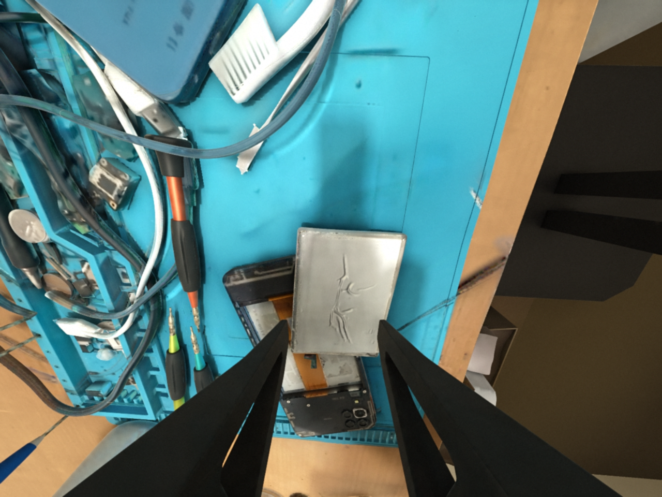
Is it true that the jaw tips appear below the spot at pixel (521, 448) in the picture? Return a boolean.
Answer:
false
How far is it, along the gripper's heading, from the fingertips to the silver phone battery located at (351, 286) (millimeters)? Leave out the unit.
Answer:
17
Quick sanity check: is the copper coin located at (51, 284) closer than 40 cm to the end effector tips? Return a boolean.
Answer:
true
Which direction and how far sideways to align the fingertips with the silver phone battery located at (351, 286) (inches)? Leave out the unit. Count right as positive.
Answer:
0.4
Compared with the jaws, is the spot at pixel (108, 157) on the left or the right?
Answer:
left
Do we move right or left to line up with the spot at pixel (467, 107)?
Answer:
right
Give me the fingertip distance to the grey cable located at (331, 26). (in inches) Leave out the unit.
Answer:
5.0
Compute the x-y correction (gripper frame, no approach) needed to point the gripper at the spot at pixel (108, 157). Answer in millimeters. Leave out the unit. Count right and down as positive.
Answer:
-122, -84
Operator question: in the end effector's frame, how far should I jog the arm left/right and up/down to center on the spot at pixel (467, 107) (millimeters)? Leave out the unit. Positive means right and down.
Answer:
66, -106
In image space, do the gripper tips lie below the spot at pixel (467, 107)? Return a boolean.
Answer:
true
